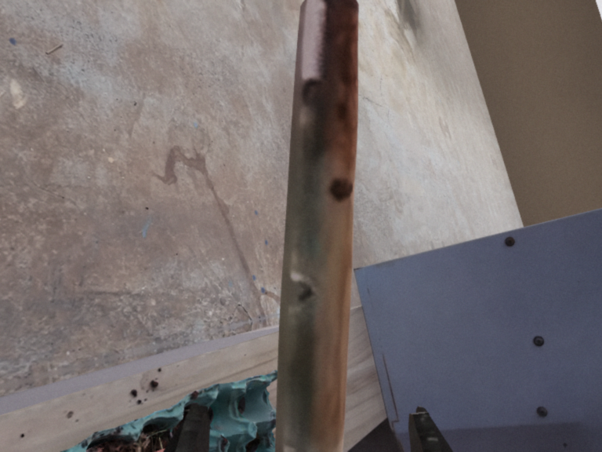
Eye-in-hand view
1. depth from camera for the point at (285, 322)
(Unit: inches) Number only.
5.5
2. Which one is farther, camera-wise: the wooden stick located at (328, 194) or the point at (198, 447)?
wooden stick located at (328, 194)
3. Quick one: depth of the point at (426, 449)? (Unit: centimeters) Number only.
9.1
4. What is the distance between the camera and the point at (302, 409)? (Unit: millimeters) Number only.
135
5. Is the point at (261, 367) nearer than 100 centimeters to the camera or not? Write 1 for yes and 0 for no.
1
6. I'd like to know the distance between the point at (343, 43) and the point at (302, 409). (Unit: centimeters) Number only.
10.0
